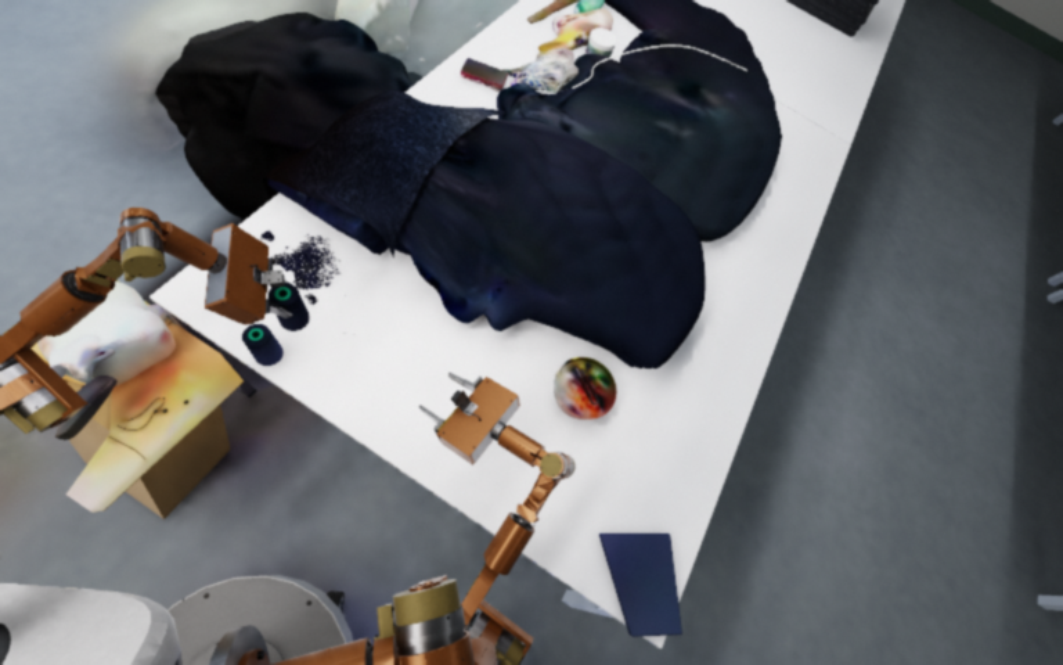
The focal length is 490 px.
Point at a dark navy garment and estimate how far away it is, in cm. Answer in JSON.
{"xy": [397, 157], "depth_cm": 113.1}
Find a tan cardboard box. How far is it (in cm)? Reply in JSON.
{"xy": [166, 417], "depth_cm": 117.9}
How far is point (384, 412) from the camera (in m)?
1.16
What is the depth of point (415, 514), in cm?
172.9
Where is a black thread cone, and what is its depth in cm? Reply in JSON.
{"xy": [278, 294], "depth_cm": 95.4}
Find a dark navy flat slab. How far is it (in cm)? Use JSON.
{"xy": [641, 561], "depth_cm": 112.3}
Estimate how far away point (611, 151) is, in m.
1.58
